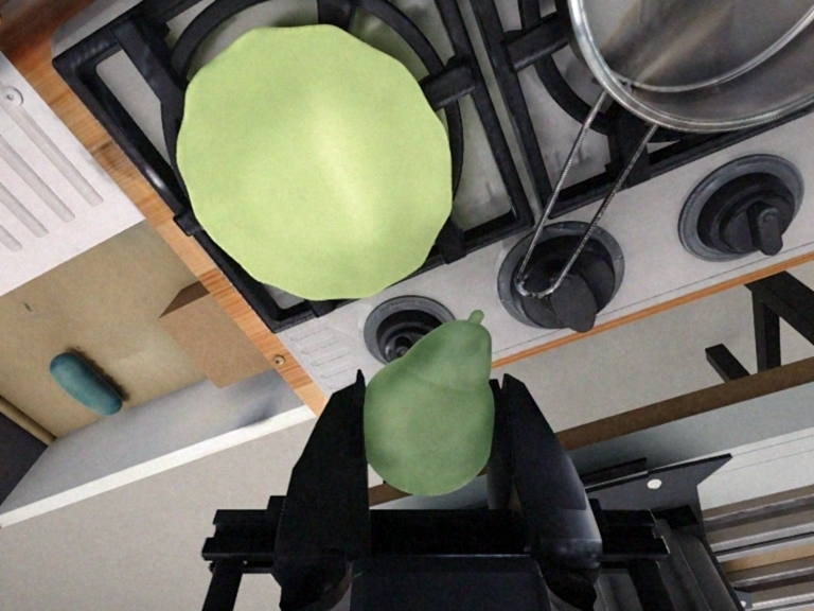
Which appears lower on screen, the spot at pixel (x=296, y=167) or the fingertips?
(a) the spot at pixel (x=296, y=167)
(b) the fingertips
(b) the fingertips
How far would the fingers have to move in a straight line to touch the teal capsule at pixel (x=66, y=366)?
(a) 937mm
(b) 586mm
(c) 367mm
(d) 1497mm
(c) 367mm
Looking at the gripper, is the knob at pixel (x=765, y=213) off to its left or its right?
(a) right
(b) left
(a) right
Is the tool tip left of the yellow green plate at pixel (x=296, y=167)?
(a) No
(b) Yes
(a) No
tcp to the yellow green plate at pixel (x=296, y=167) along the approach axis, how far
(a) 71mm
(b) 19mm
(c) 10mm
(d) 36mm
(a) 71mm
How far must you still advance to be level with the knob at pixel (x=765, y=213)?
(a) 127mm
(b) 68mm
(b) 68mm
